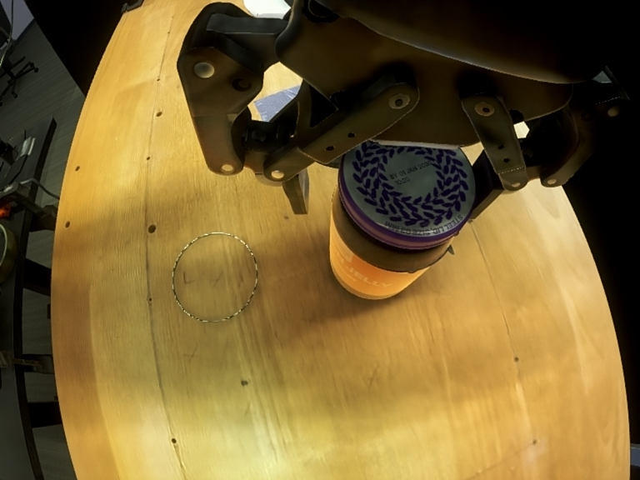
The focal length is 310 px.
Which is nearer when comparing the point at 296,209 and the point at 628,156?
the point at 296,209

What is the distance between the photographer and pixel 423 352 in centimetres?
22.4

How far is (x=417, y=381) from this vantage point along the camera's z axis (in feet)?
0.708

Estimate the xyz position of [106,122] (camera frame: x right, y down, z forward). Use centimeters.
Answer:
(-29.1, -15.9, 32.5)

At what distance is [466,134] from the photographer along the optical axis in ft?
0.290

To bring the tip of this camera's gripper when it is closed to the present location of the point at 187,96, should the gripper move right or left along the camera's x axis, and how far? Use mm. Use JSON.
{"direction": "left", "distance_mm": 72}

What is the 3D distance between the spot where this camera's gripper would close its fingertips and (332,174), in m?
0.122

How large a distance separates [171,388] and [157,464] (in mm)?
77

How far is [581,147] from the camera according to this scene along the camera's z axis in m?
0.080

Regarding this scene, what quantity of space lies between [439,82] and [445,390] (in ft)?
0.744

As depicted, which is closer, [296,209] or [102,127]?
[296,209]

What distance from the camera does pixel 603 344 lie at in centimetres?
21.1

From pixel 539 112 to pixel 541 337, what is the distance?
0.239m

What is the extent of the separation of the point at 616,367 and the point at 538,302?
146mm

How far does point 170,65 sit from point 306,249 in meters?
0.348

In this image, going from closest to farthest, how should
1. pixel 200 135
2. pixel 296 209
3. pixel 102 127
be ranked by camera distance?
pixel 200 135 < pixel 296 209 < pixel 102 127

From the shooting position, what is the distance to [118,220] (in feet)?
0.891

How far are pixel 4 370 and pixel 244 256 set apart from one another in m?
0.392

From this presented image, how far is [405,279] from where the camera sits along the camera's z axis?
0.559 feet

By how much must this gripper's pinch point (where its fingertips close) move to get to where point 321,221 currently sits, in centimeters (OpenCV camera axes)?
(-3.5, 0.0, 9.4)

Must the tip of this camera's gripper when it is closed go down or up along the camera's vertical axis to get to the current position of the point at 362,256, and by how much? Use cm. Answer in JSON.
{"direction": "down", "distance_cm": 2.4}

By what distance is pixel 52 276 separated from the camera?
0.823ft

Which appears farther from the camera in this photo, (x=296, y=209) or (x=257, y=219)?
(x=257, y=219)

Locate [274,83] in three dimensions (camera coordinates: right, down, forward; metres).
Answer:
(-0.054, -0.186, 0.329)

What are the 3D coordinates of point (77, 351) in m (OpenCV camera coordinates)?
(-0.241, 0.111, 0.224)

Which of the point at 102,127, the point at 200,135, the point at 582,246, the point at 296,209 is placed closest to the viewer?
the point at 200,135

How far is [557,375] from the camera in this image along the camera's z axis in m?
0.207
